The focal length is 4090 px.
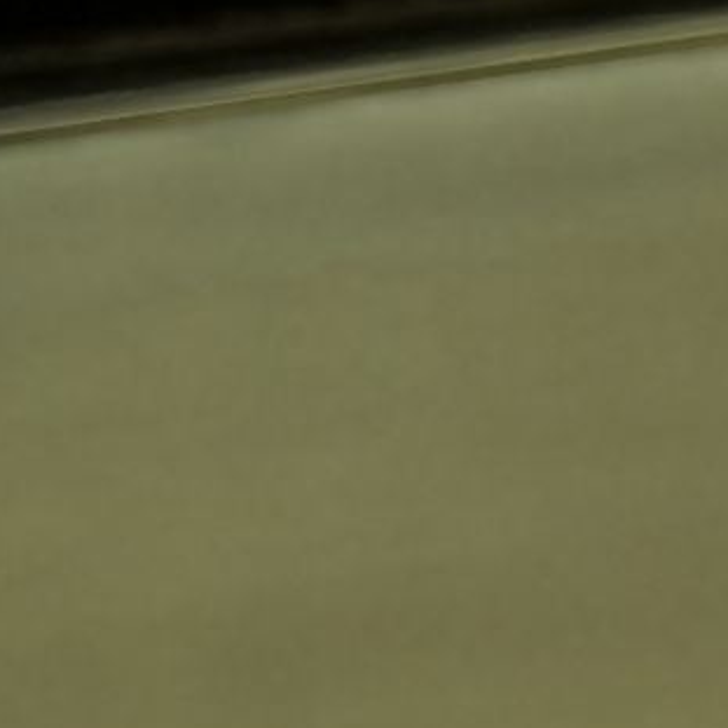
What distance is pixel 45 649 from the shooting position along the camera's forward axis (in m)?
0.460

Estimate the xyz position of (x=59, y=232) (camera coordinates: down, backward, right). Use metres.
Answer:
(-0.014, -0.441, -0.033)

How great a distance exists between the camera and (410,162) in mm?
447

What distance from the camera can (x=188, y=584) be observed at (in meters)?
0.461

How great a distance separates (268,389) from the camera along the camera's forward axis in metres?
0.454

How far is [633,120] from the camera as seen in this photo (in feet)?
1.479

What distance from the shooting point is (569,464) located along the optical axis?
46.5 cm

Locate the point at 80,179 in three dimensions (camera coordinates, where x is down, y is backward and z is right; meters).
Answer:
(-0.020, -0.439, -0.030)

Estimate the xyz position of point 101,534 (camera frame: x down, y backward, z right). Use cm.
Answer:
(1.9, -45.6, -2.9)

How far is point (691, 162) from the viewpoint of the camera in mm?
454

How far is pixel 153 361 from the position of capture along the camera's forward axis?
17.69 inches

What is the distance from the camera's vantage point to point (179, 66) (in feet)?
1.479
